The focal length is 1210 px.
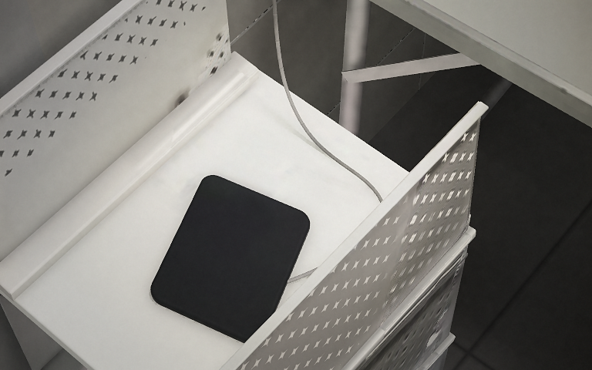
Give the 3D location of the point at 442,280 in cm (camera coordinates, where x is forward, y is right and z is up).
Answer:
(116.1, 14.1, -9.2)

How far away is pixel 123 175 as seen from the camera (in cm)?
116.3

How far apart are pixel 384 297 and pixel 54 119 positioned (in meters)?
0.327

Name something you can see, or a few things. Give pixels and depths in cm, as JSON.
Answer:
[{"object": "grey cable", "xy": [288, 95], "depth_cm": 115.8}, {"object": "black slab", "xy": [212, 280], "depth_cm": 110.2}]

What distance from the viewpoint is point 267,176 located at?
1176 mm

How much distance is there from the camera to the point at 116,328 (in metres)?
1.088

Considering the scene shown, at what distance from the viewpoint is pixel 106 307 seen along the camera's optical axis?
1.100 meters

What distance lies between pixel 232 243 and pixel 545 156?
0.766 m

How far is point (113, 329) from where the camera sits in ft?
3.568

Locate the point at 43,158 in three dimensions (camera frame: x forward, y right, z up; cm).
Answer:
(107.0, -22.4, 2.4)

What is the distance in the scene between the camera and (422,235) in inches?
40.98

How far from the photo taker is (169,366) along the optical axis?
3.500 ft

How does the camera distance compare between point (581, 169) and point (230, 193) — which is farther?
point (581, 169)

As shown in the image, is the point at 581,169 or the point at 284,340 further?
the point at 581,169

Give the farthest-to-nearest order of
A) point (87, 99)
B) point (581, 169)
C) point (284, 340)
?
point (581, 169)
point (87, 99)
point (284, 340)

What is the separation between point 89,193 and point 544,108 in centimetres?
87.3

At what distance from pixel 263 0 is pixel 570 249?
0.639 meters

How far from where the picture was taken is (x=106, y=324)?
3.577ft
